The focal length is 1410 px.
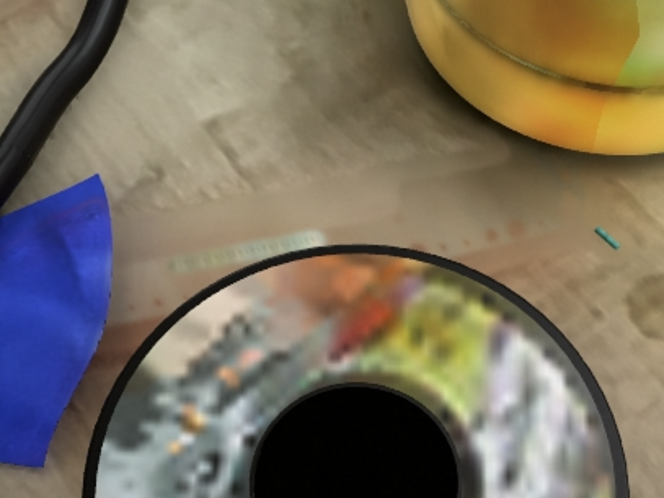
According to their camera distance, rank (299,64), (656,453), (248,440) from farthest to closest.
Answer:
(299,64) > (656,453) > (248,440)

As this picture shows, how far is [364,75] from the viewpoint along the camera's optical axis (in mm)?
225

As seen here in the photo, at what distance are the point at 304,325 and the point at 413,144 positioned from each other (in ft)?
0.27

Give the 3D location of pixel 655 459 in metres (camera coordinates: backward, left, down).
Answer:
(-0.192, -0.045, 0.029)

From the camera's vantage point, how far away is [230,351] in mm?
141

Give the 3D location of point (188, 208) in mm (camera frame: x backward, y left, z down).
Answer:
(-214, 22, -6)

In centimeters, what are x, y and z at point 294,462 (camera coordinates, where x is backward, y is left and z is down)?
(-13.6, 0.4, 2.1)

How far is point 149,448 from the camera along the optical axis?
0.14 metres

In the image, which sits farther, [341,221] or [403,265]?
[341,221]

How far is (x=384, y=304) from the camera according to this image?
143 millimetres

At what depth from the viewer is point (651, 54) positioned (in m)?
0.19

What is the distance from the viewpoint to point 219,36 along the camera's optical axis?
0.755 feet

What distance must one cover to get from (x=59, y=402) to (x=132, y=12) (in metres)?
0.07

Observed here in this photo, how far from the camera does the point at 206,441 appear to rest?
13.6 cm

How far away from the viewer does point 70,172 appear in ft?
0.71

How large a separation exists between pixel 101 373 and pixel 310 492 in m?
0.07

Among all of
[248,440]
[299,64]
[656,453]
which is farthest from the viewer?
[299,64]

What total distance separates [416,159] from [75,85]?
0.06 metres

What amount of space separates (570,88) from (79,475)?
0.09m

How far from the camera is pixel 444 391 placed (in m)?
0.14

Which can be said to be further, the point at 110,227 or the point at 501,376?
the point at 110,227

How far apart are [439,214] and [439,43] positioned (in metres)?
0.03

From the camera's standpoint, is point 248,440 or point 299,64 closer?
point 248,440
